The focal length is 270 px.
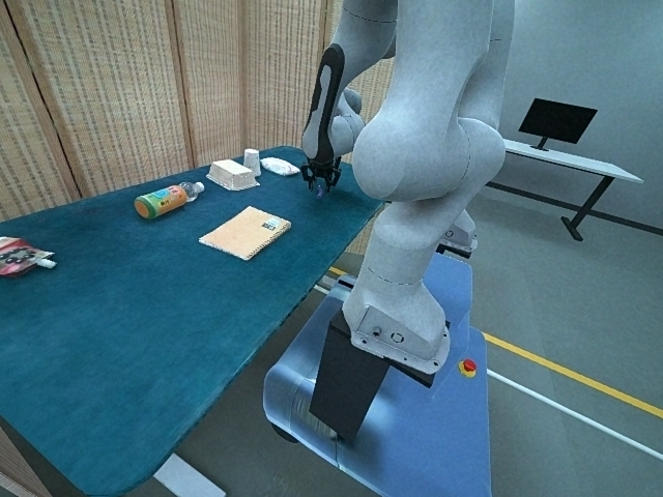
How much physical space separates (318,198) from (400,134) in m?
0.715

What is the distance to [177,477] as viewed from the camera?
2.788 feet

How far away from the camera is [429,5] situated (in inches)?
11.60

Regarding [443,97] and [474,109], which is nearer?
[443,97]

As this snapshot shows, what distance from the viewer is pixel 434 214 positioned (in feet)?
1.345

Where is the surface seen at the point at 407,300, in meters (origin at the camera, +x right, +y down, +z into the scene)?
(0.131, 0.090, 0.463)

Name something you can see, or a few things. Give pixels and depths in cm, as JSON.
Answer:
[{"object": "red pouch", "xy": [22, 260], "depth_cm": 52.0}, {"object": "brown spiral notebook", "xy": [230, 236], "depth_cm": 71.6}, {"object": "orange juice bottle", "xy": [167, 198], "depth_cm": 74.7}, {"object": "white tissue pack", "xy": [272, 167], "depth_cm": 116.2}]

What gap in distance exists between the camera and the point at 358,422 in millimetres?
651

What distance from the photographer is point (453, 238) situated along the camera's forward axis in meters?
0.865

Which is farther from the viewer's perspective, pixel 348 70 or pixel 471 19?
pixel 348 70

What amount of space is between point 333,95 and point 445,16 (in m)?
0.306

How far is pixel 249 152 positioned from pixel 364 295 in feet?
2.694

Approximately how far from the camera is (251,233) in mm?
740

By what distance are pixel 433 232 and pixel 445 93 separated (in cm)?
18.5

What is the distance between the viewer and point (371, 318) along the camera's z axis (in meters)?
0.487

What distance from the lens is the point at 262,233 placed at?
2.454 feet

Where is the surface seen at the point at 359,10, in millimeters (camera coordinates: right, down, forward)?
(50, -419, 475)
